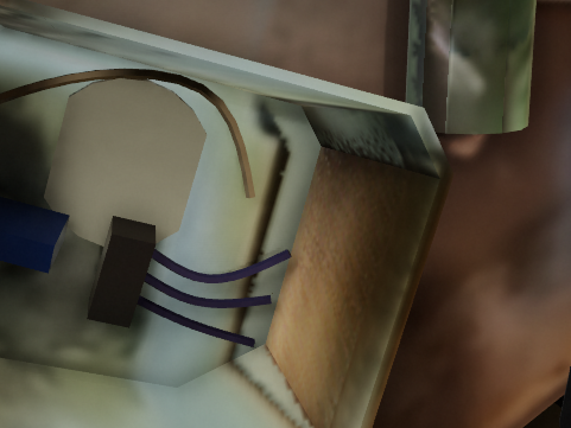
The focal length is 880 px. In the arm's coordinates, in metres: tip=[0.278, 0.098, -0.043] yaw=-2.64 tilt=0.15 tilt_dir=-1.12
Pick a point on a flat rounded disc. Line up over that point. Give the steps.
Flat rounded disc: at (143, 155)
Spot straight below the gripper: (117, 157)
Gap right in the image ≈ 0.004 m
Gap up in the image ≈ 0.000 m
Image right, in the arm's axes = (cos(yaw), sin(yaw)) = (cos(-2.64), sin(-2.64)) = (-0.877, -0.481)
Image up, in the arm's axes = (-sin(yaw), cos(yaw)) = (0.481, -0.877)
Move = gap right · image right + gap up · image up = 0.004 · (-0.877, -0.481) + 0.000 · (0.481, -0.877) = (-0.004, -0.002) m
New position = tip + move = (0.278, 0.098) + (-0.004, -0.002) = (0.274, 0.096) m
Length of the move = √((-0.004)² + (-0.002)²) = 0.004 m
Lined up already (within 0.02 m)? 0.004 < 0.02, so yes
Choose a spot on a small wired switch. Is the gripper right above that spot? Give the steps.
Small wired switch: at (106, 299)
Spot straight below the gripper: (117, 157)
Gap right in the image ≈ -0.002 m
Gap up in the image ≈ -0.018 m
Image right, in the arm's axes = (cos(yaw), sin(yaw)) = (cos(-2.64), sin(-2.64)) = (-0.877, -0.481)
Image up, in the arm's axes = (-sin(yaw), cos(yaw)) = (0.481, -0.877)
Move = gap right · image right + gap up · image up = -0.002 · (-0.877, -0.481) + (-0.018) · (0.481, -0.877) = (-0.007, 0.017) m
New position = tip + move = (0.278, 0.098) + (-0.007, 0.017) = (0.271, 0.115) m
Length of the move = √((-0.007)² + 0.017²) = 0.018 m
Lined up (within 0.02 m)? 0.018 < 0.02, so yes
